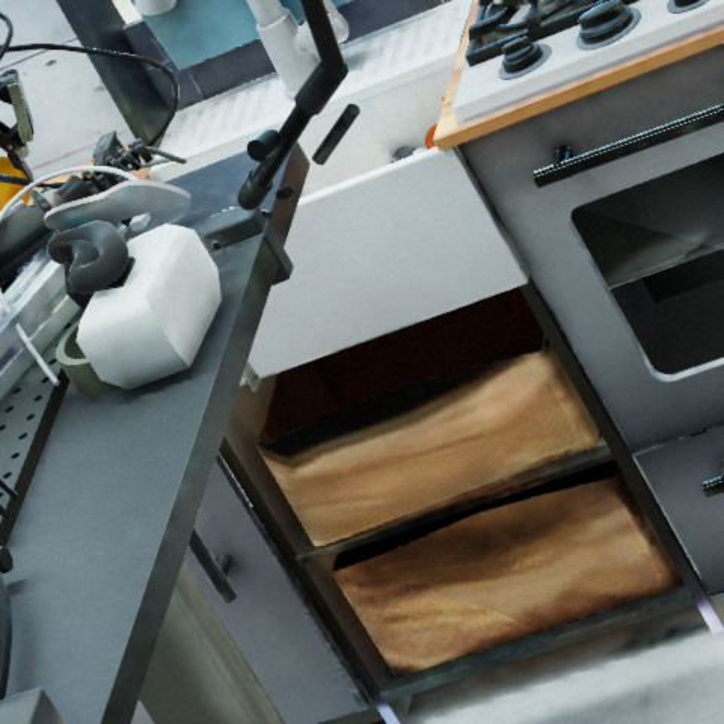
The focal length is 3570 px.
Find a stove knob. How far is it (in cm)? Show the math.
Pixel: (515, 58)
Edge pixels: (502, 63), (538, 45)
Apparent size = sqrt((538 - 502)^2 + (63 - 45)^2) = 40 px
Actual size ≈ 3.4 cm
Depth = focal length * actual size / apparent size = 3570 * 3.4 / 40 = 303.4 cm
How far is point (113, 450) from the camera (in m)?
2.544
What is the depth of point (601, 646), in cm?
338.8
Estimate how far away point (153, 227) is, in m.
2.847
